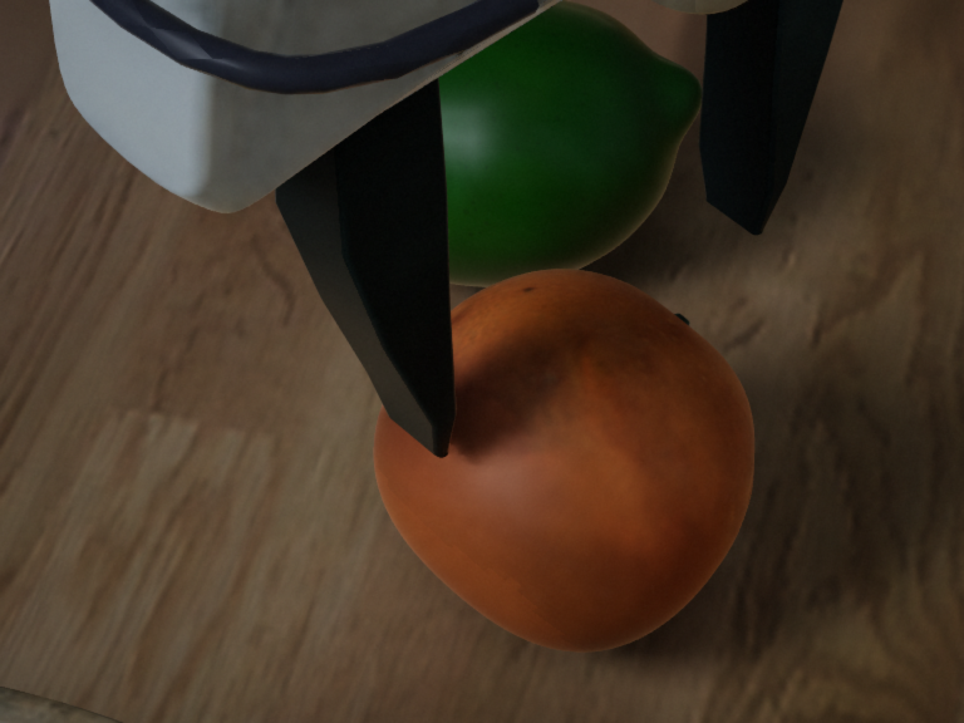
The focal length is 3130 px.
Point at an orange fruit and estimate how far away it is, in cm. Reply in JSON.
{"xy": [552, 456], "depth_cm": 60.4}
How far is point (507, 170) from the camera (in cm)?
68.7
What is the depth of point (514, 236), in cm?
69.6
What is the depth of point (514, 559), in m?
0.609
